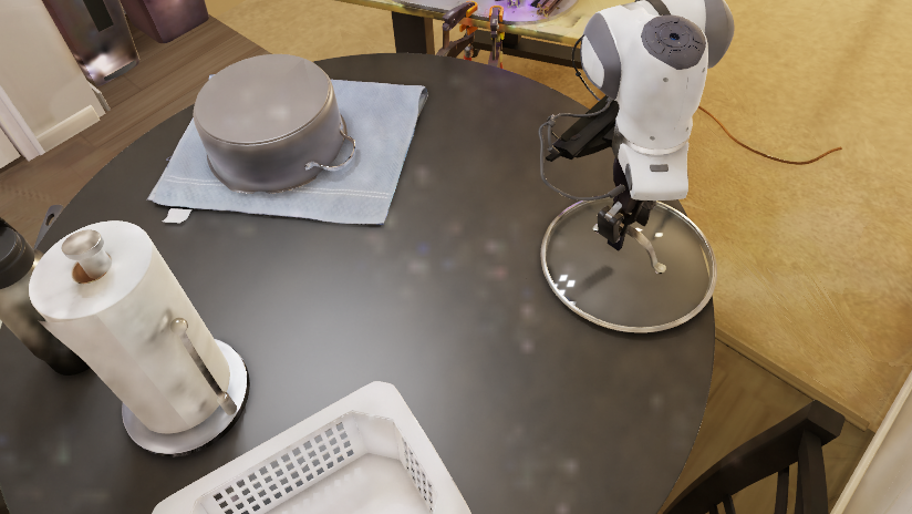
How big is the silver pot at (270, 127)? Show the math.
Real size ≈ 23.0 cm
Edges: (206, 149), (336, 97)
Size in pixels = √((336 - 206)² + (149 - 97)²) = 140 px
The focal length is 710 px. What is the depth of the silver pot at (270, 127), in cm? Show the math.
Distance = focal length · real size / size in pixels = 710 · 23.0 / 140 = 116.6 cm
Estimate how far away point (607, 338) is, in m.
0.98
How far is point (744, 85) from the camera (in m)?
2.39
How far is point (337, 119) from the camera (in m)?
1.23
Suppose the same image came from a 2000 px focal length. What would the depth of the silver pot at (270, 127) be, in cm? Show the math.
Distance = focal length · real size / size in pixels = 2000 · 23.0 / 140 = 328.6 cm
